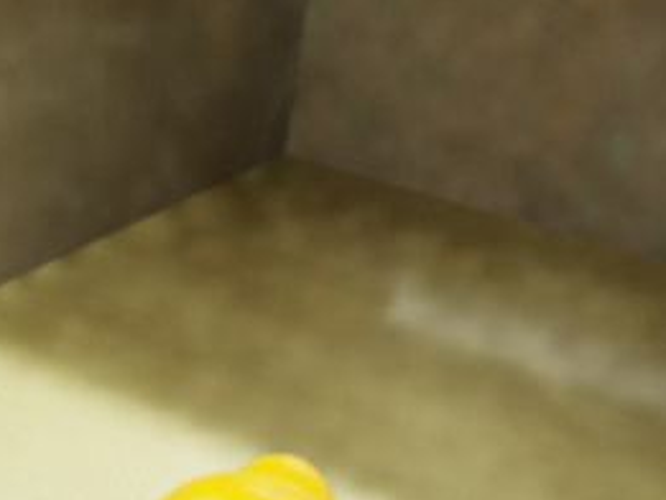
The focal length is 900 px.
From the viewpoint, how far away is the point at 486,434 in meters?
0.291

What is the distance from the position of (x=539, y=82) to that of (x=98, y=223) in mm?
238

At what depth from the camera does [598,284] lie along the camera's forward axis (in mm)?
435

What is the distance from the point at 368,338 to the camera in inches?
13.44

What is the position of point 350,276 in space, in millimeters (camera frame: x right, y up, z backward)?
(7, -13, -393)

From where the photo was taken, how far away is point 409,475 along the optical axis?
0.859 feet

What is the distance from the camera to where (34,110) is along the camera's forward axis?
1.065ft

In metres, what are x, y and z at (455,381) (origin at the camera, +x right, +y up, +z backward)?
(0.043, -0.048, -0.321)

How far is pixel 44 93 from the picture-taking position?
12.90 inches

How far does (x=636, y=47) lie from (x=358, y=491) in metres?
0.300

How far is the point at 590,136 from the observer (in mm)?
481

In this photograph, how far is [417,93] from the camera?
0.509 meters

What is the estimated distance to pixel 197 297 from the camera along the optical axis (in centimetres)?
34.9

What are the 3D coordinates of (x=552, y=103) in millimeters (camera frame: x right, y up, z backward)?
(110, 72, -484)
